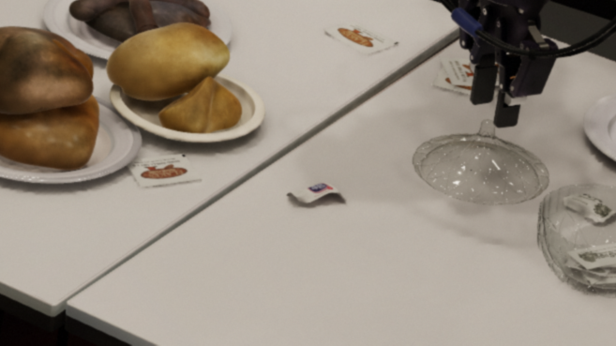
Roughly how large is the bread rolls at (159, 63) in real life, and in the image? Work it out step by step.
Actual size: about 11.4 cm
Opposite edges: (108, 79), (225, 44)
Size in pixels = sqrt((225 - 108)^2 + (79 - 44)^2) = 122 px
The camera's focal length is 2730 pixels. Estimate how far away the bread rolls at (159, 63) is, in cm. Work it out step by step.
Distance = focal length * actual size / size in pixels = 2730 * 11.4 / 122 = 255.1 cm
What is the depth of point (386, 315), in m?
2.291
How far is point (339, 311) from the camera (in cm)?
228.9
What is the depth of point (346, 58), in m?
2.712
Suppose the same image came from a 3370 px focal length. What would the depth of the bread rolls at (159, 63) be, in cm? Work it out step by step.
Distance = focal length * actual size / size in pixels = 3370 * 11.4 / 122 = 314.9 cm
